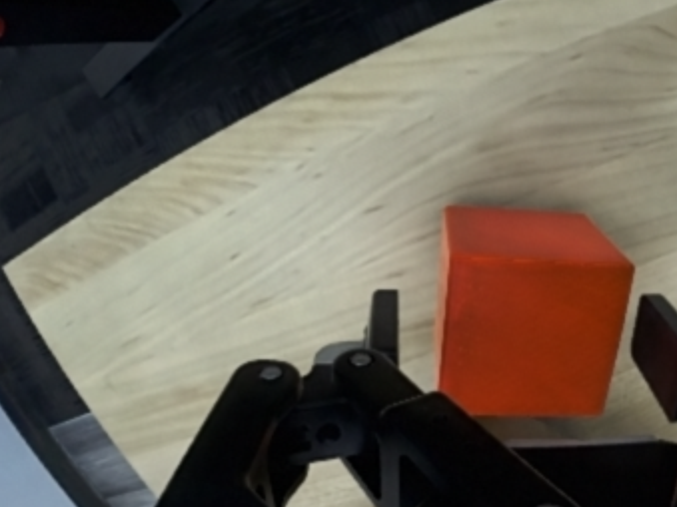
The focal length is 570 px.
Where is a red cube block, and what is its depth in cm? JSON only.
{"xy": [562, 344], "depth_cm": 15.4}
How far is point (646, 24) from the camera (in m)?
0.17
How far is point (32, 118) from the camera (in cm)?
105.2
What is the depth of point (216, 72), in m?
1.02
